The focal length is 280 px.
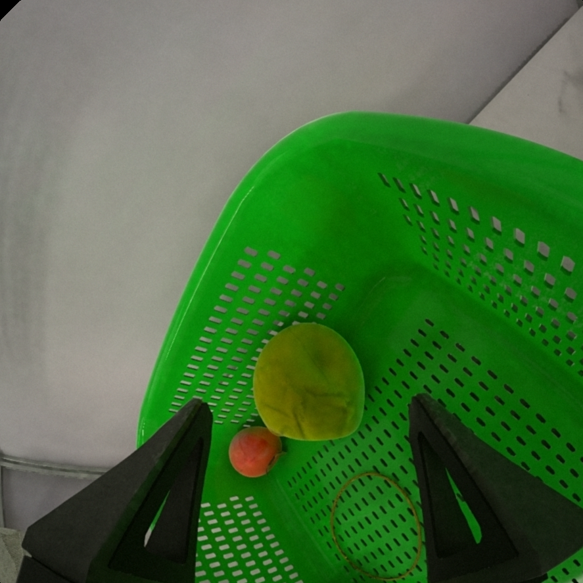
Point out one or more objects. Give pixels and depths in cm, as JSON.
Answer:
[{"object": "rubber band", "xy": [407, 573], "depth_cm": 9.5}, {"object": "green plastic basket", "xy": [371, 237], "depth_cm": 14.4}, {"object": "small red fake fruit", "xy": [246, 455], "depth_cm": 16.8}]

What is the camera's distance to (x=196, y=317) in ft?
0.482

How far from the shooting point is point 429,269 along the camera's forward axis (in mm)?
139

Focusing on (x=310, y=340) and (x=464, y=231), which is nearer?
(x=464, y=231)

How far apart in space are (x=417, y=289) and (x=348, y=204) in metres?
0.067

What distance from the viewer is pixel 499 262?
7.1 cm

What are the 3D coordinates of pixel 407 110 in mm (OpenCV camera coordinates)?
(81, -130, 162)

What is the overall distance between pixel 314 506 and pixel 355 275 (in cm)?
16.3

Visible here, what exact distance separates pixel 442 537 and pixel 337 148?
0.458 ft

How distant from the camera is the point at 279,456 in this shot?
18.9 cm

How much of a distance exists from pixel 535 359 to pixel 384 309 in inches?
3.71

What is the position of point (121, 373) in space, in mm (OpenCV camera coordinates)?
(-193, 91, 272)

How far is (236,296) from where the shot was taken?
14.9cm

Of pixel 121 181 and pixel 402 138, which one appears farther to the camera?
pixel 121 181

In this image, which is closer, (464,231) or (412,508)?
(464,231)

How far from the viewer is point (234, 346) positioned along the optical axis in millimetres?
164

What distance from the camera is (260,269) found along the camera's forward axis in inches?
5.79

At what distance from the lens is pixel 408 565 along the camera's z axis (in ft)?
0.323
